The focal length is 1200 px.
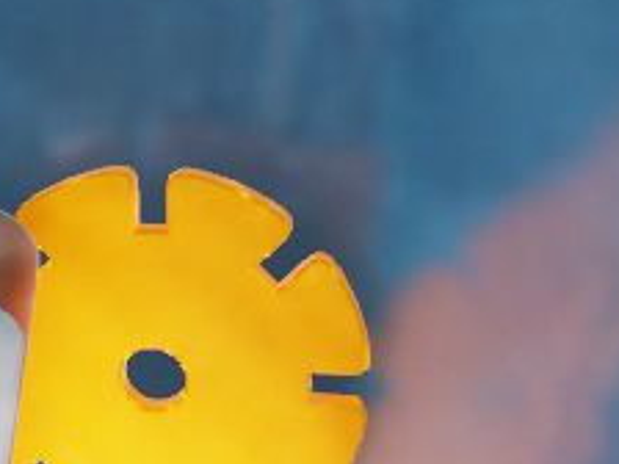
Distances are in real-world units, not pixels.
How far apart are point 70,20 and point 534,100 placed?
34 millimetres

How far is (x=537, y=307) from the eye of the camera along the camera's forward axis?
0.227 feet

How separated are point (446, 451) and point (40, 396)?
31 millimetres

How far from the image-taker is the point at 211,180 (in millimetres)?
83

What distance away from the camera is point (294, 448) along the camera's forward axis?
0.292 ft

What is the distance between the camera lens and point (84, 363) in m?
0.088

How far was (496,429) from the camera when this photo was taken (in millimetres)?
72

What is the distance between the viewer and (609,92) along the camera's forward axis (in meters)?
0.063

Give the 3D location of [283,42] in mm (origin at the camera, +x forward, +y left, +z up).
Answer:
(88, 2, 14)

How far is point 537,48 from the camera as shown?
0.069 meters

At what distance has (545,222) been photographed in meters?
0.069

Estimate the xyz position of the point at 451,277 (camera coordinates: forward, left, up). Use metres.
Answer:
(0.079, -0.009, -0.003)
